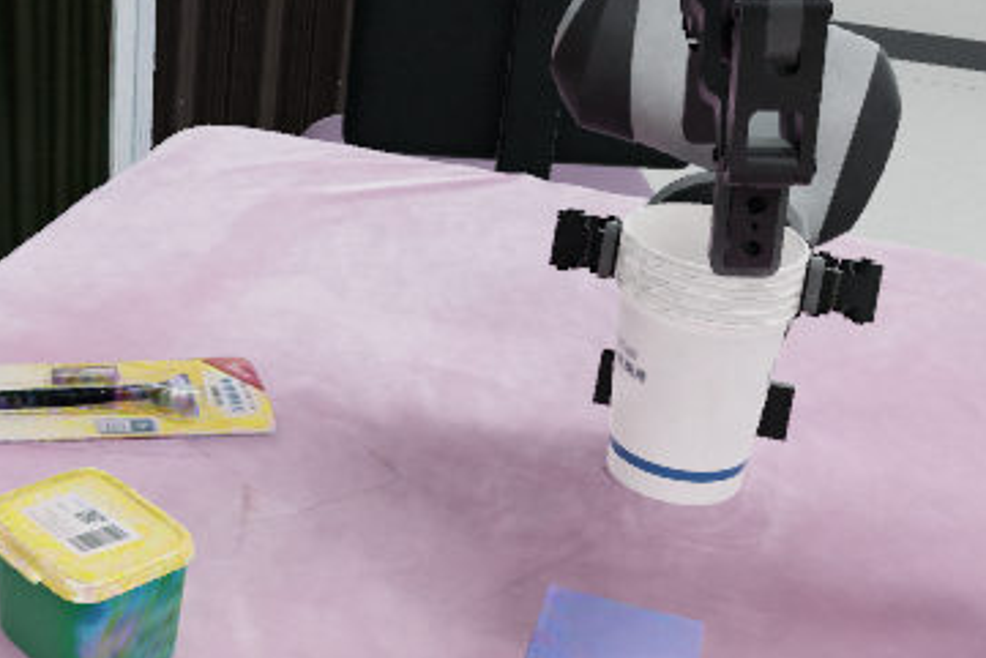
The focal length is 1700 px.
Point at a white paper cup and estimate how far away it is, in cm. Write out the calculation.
Location: (684, 419)
Opposite edges: (612, 381), (761, 408)
Span in pixels = √((761 − 612)² + (408 − 381)²) = 151 px
Real span ≈ 5.8 cm
Distance from the camera = focal length × real span ÷ span in pixels = 1700 × 5.8 ÷ 151 = 65.3 cm
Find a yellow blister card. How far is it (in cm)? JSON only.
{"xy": [217, 408], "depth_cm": 101.9}
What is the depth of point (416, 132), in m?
1.86
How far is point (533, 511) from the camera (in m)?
0.94
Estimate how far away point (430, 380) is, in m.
1.08
